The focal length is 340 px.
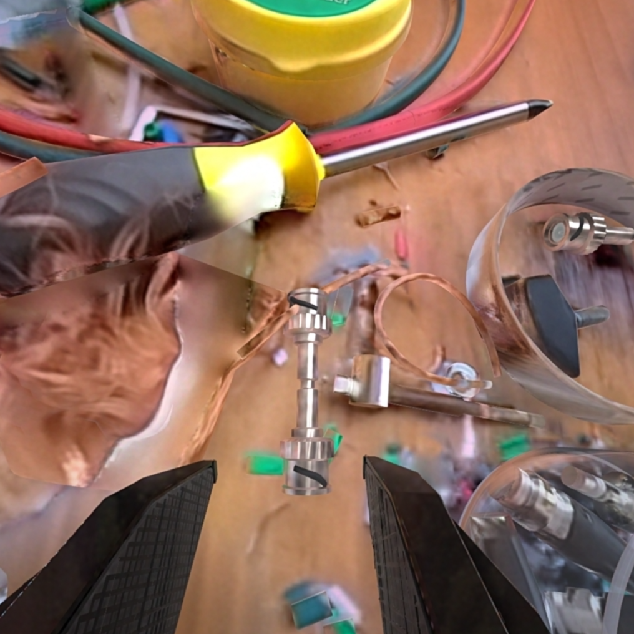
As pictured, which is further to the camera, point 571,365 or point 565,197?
point 565,197

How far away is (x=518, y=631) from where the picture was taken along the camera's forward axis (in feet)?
0.12

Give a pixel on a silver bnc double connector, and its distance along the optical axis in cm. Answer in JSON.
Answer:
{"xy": [307, 335], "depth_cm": 9.7}

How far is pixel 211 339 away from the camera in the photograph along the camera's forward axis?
0.305 ft

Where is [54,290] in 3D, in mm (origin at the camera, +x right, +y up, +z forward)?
(-74, 7, 95)

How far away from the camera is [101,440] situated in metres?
0.09

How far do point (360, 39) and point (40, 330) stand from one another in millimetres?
119

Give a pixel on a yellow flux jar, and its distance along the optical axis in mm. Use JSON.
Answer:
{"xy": [356, 82], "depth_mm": 114}

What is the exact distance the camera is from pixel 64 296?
91 mm

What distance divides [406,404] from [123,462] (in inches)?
3.04

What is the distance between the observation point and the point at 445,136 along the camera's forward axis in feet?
0.41

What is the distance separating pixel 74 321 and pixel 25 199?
33mm

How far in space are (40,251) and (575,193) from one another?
172mm

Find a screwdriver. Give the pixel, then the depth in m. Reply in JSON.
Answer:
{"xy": [39, 223], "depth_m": 0.085}

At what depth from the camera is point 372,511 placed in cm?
6.6

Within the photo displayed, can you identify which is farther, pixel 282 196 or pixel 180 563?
pixel 282 196

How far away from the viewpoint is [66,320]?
0.08m

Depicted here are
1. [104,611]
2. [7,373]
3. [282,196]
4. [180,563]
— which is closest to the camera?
[104,611]

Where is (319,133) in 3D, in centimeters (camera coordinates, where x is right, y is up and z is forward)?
(0.1, 6.8, 12.5)

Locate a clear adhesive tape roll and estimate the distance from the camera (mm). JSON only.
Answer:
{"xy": [591, 184], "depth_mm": 120}

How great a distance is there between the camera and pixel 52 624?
1.30 inches
